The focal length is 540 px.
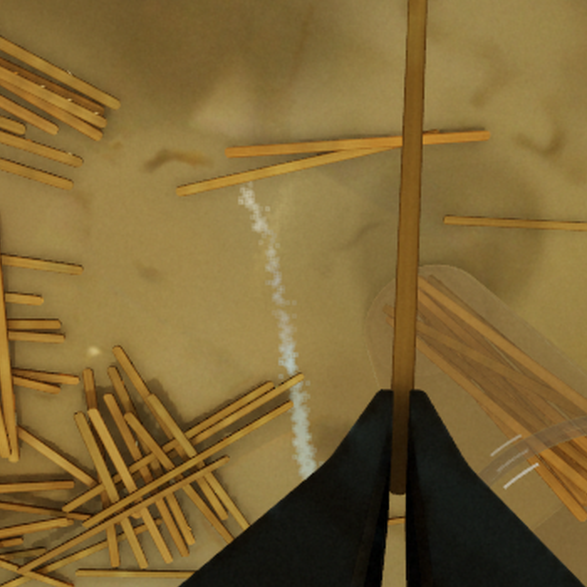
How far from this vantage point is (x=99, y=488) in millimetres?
328

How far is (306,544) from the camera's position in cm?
6.0

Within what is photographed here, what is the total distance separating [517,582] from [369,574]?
0.05m

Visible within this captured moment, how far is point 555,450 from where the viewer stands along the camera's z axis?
228mm

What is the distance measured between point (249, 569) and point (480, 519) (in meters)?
0.03

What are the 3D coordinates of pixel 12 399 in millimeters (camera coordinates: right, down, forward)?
(-136, 52, 299)

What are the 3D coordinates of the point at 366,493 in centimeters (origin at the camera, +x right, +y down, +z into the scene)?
(1.0, 2.5, 7.0)

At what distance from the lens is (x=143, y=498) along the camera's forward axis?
0.34 meters

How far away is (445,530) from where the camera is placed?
0.06m

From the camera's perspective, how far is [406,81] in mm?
130

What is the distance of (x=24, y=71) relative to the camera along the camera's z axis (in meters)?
0.24

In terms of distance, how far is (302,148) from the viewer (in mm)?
261

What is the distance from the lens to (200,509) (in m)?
0.35

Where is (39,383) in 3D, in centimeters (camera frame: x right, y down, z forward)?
(-12.4, 4.4, 30.0)
